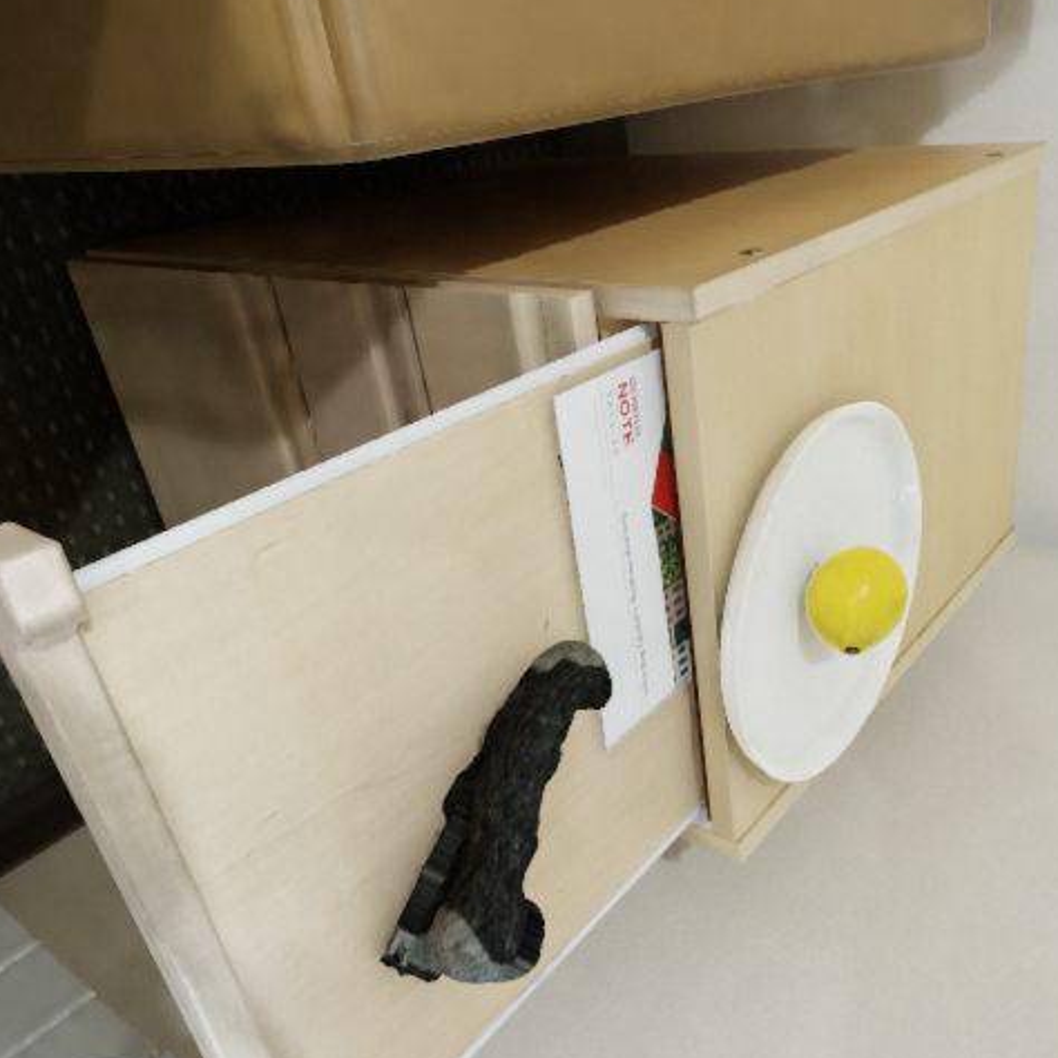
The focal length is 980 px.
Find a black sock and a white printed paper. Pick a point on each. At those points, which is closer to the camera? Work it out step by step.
Black sock: pixel (485, 907), depth ~ 41.5 cm
White printed paper: pixel (635, 637), depth ~ 57.2 cm
Compare the depths: 41.5 < 57.2
Closer: black sock
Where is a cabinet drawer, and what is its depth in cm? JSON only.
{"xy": [193, 373], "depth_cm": 79.6}
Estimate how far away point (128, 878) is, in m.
0.354
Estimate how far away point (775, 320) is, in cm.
56.8
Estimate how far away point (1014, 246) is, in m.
0.860
